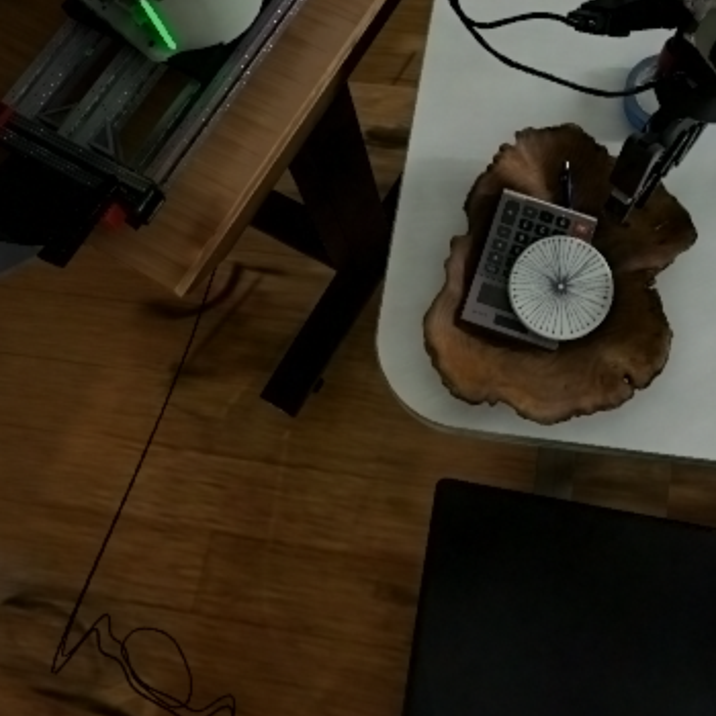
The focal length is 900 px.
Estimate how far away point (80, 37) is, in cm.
104.4
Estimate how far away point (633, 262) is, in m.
0.90
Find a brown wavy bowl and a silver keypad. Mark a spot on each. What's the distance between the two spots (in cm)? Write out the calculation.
Brown wavy bowl: pixel (661, 238), depth: about 90.4 cm
Silver keypad: pixel (514, 224), depth: about 91.2 cm
Gap across the image: about 14.9 cm
Depth gap = 91.2 - 90.4 = 0.8 cm
Straight-line distance = sqrt(gap across the image^2 + depth gap^2) = sqrt(14.9^2 + 0.8^2) = 14.9 cm
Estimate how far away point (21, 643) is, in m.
1.55
